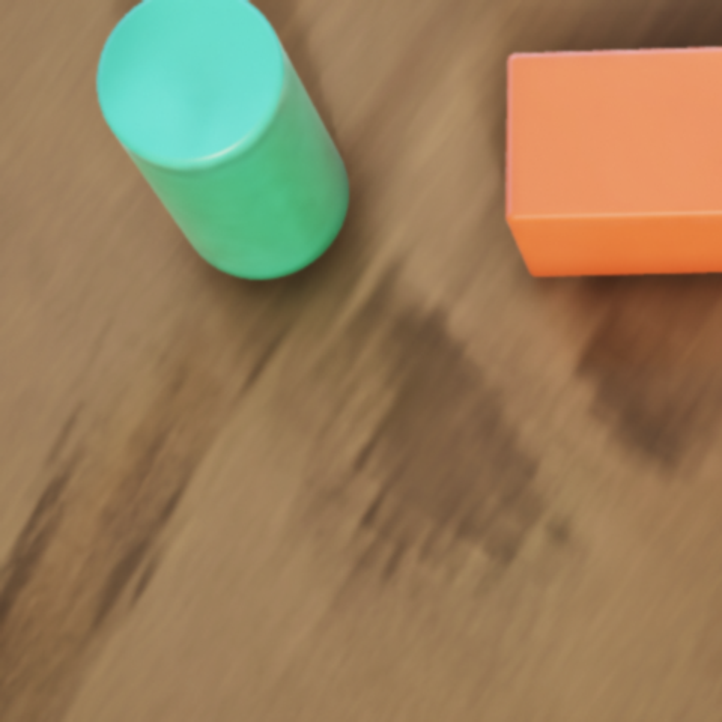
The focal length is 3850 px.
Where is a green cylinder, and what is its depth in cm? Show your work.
Position in the image: (200, 137)
Edge pixels: (149, 184), (301, 82)
Span in the image = √((301 - 149)² + (184 - 82)²) = 183 px
Actual span ≈ 2.8 cm
Distance from the camera = focal length · actual span / span in the image = 3850 · 2.8 / 183 = 58.9 cm
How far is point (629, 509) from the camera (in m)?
0.611
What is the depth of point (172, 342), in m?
0.629
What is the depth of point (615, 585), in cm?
60.8
